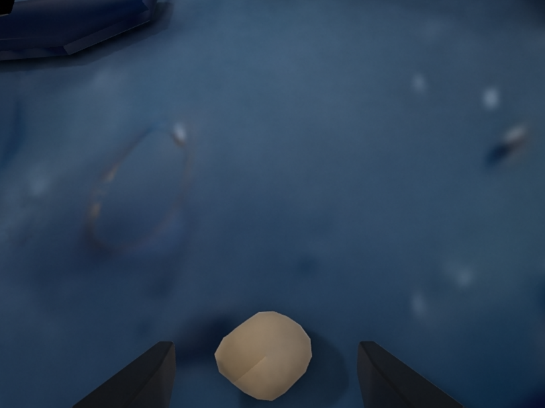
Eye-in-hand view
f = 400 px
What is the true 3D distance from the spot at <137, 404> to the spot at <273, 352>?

43 mm

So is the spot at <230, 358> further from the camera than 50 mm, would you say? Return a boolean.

True

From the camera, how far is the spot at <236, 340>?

118 mm

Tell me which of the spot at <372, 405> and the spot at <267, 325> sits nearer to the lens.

The spot at <372, 405>

